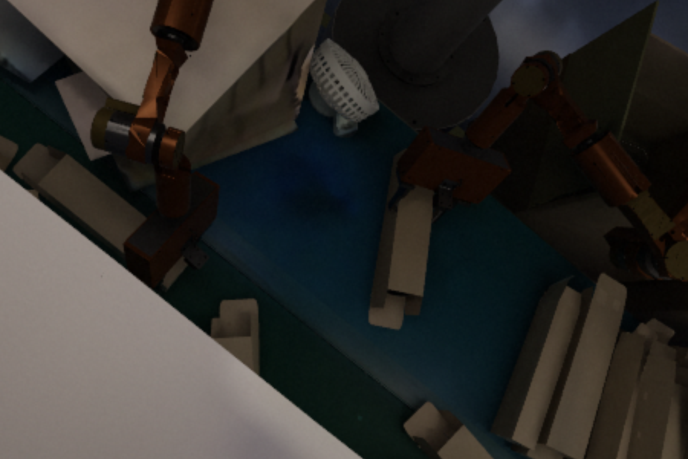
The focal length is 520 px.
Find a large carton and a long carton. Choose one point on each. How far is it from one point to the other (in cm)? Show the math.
Large carton: pixel (216, 132), depth ≈ 82.3 cm
Long carton: pixel (540, 364), depth ≈ 90.2 cm
Offset in the image plane ≈ 67.6 cm
Depth offset = 90.2 - 82.3 = 7.9 cm
Distance = √(offset in the image plane² + depth offset²) = √(67.6² + 7.9²) = 68.1 cm
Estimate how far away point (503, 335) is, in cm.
97.0
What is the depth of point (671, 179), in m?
1.25
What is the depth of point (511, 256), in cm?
99.8
